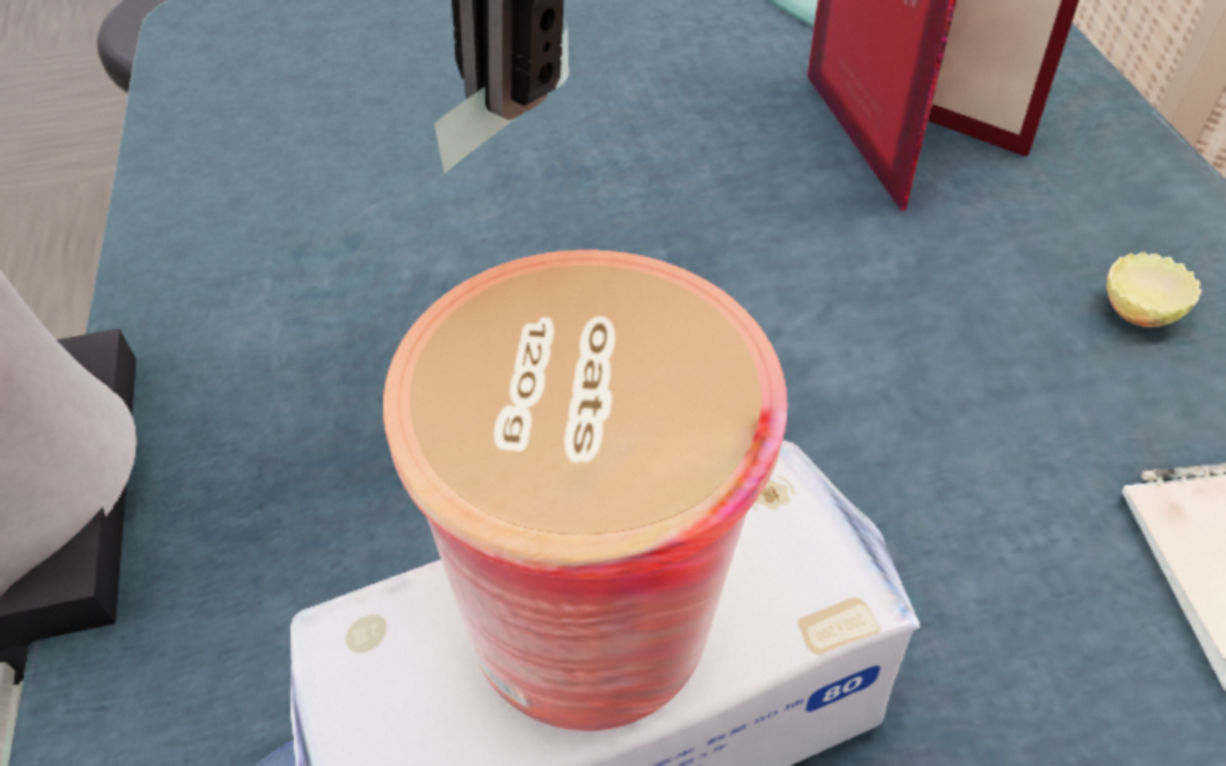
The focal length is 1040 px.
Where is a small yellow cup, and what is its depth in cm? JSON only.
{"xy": [1162, 304], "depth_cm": 59.0}
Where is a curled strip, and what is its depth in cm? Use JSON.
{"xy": [455, 136], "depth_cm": 30.2}
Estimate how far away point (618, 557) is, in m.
0.240
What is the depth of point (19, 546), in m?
0.461
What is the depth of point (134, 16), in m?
1.359
